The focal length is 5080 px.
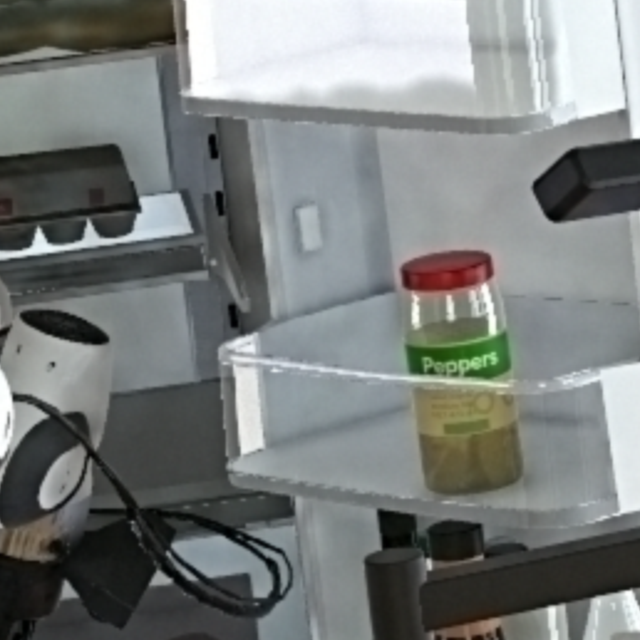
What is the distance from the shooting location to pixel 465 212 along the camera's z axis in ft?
11.881

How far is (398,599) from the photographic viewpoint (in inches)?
110.77

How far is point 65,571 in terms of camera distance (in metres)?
3.744

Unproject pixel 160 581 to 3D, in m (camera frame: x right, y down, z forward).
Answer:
(-0.125, 0.205, 3.985)

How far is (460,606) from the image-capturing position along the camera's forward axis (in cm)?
282.7

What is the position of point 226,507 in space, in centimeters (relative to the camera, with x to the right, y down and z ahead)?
(-7.3, 14.7, 400.0)

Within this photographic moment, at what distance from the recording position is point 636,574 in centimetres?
285.4

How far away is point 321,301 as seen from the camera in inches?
143.86

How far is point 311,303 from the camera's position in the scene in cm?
364.8

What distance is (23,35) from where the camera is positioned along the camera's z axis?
3897 millimetres

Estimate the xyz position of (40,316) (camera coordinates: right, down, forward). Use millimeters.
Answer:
(-203, -3, 3692)

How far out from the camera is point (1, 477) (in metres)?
3.602
